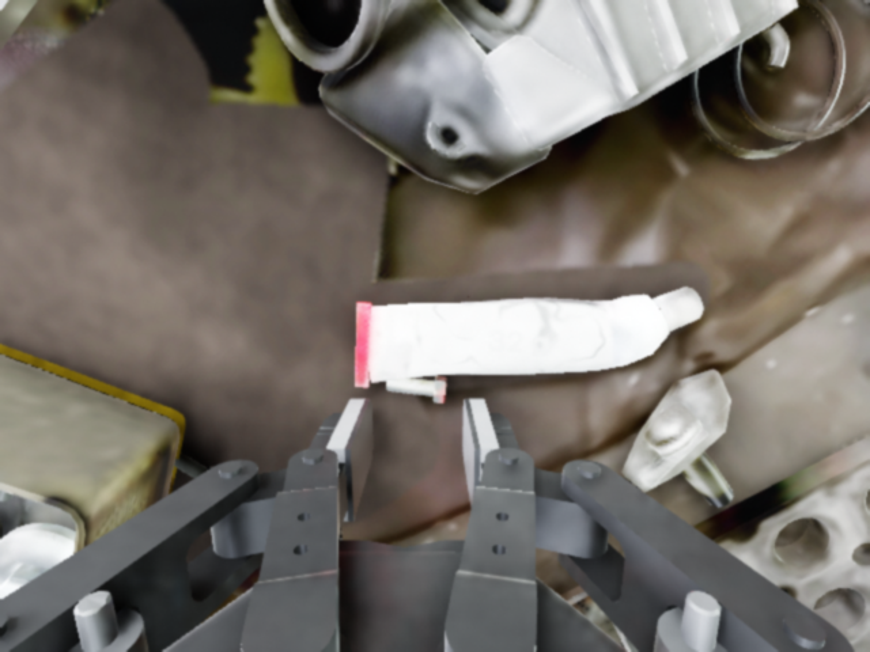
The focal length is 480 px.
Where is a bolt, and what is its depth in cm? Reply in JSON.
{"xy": [413, 387], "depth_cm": 16.0}
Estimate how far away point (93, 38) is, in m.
0.140
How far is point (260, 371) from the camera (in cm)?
16.5
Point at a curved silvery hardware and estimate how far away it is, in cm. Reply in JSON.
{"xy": [776, 38], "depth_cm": 13.7}
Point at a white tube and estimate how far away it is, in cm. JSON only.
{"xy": [589, 341], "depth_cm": 14.6}
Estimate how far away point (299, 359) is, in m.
0.164
